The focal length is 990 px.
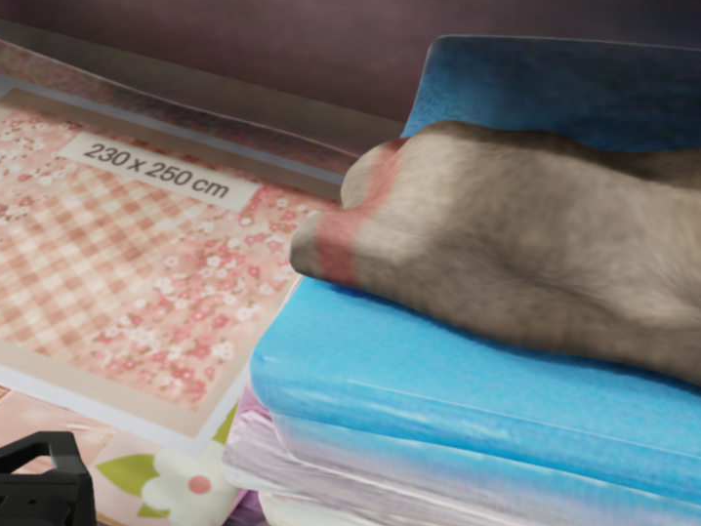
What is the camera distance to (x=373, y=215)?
35.8 centimetres

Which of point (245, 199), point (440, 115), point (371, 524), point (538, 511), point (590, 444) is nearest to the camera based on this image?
point (590, 444)

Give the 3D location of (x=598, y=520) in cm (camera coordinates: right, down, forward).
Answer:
(8.3, 8.6, 32.7)

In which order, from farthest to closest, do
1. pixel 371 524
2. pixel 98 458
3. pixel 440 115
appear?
1. pixel 440 115
2. pixel 98 458
3. pixel 371 524

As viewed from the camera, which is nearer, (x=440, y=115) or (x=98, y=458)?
(x=98, y=458)

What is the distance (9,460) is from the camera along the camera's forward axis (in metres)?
0.360

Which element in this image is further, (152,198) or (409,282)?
(152,198)

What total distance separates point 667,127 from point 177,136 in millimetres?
341

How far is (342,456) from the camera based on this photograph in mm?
360

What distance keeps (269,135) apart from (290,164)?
38 mm

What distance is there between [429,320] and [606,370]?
0.214ft

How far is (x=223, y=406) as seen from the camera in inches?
18.22

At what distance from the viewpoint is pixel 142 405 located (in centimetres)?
46.4

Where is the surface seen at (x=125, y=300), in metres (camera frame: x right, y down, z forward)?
(-0.119, 0.020, 0.523)

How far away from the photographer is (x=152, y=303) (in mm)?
520

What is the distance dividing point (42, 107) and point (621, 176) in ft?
1.498

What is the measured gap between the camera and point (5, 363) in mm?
490

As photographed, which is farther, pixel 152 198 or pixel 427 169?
pixel 152 198

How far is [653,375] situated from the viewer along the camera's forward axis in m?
0.330

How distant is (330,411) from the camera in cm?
34.5

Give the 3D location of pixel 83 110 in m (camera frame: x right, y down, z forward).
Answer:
(-0.178, -0.101, 0.659)

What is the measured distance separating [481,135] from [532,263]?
48mm

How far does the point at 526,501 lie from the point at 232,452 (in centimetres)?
11.7
